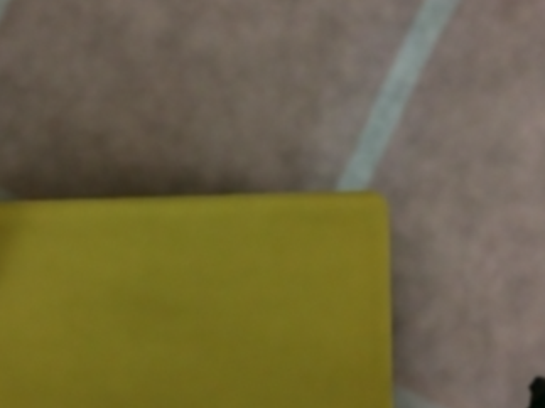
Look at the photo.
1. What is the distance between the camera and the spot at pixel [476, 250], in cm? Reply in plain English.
In camera coordinates, the spot at pixel [476, 250] has a depth of 9.3 centimetres.
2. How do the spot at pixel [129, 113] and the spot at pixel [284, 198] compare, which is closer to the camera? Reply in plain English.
For the spot at pixel [129, 113] versus the spot at pixel [284, 198], closer to the camera is the spot at pixel [284, 198].
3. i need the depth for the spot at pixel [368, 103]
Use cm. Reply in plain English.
The camera sees the spot at pixel [368, 103] at a depth of 9.2 centimetres.
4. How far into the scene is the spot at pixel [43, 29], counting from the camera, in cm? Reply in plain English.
The z-distance from the camera to the spot at pixel [43, 29] is 9.0 centimetres.
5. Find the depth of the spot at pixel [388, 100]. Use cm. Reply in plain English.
The spot at pixel [388, 100] is at a depth of 9.3 centimetres.
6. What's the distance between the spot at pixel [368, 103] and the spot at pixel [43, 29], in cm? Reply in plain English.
The spot at pixel [368, 103] and the spot at pixel [43, 29] sit about 3.2 centimetres from each other.
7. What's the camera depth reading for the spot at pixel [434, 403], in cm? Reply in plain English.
The spot at pixel [434, 403] is at a depth of 9.2 centimetres.
